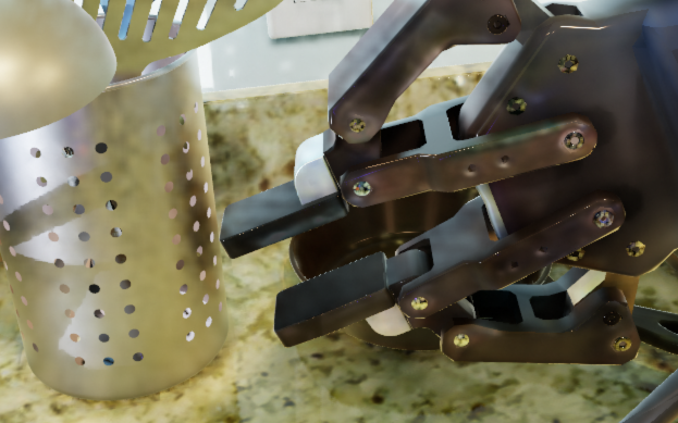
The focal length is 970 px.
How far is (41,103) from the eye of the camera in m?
0.330

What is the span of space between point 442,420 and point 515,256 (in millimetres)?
244

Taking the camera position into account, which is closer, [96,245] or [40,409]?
[96,245]

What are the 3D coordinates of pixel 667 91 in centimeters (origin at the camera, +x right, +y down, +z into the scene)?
(8.1, -2.9, 24.2)

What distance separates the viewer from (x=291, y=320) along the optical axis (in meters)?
0.293

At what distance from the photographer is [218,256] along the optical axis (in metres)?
0.533

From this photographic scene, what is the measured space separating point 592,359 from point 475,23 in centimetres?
11.3

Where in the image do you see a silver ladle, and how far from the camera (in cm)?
(31, 57), 32.9 cm

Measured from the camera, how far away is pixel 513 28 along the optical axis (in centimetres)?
24.3

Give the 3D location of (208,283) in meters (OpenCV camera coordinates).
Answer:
(-0.070, 0.039, 0.521)

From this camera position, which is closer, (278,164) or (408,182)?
(408,182)

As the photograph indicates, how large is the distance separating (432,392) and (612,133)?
0.923 feet

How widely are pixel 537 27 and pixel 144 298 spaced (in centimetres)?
29.6

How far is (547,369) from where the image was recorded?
52.9cm

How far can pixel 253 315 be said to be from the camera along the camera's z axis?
1.916 ft

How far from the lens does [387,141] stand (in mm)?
283

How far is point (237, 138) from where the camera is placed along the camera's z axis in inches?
25.10

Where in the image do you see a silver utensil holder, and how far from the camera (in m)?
(199, 319), 0.520 m

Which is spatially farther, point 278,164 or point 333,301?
point 278,164
